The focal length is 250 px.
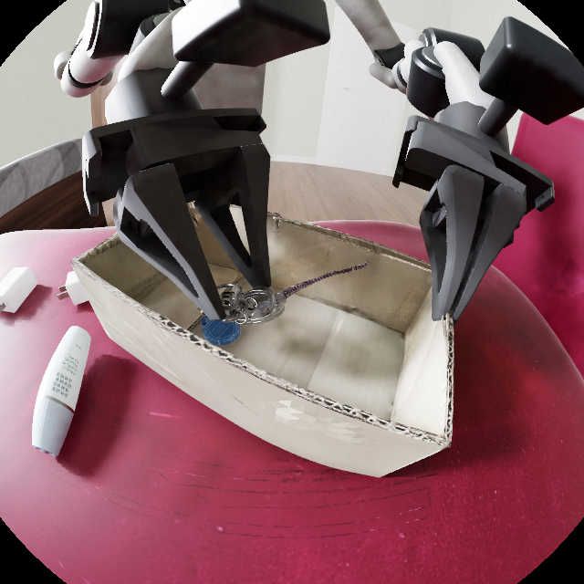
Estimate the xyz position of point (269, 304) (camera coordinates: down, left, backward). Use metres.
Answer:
(0.006, 0.011, -0.124)

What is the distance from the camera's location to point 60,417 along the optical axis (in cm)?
9.0

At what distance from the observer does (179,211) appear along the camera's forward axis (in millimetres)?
94

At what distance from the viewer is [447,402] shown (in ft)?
0.245

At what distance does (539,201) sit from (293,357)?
0.191 m

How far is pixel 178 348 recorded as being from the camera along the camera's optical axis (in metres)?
0.096

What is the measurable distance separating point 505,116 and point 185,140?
0.161m

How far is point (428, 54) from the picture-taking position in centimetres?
11.3

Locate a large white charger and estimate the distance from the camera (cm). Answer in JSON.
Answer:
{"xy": [15, 294], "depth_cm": 15.2}

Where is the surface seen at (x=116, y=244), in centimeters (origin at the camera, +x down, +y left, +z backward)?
(-3.3, 12.2, -14.5)

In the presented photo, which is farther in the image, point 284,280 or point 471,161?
point 284,280

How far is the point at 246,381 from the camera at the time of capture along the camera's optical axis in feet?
0.282

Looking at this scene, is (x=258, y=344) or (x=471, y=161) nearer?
(x=471, y=161)

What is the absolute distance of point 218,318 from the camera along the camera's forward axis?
123 mm

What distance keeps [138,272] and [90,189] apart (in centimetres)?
8.4

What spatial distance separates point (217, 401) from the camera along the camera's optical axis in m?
0.116

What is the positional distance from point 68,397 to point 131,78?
0.184m

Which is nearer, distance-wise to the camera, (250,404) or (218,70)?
(250,404)
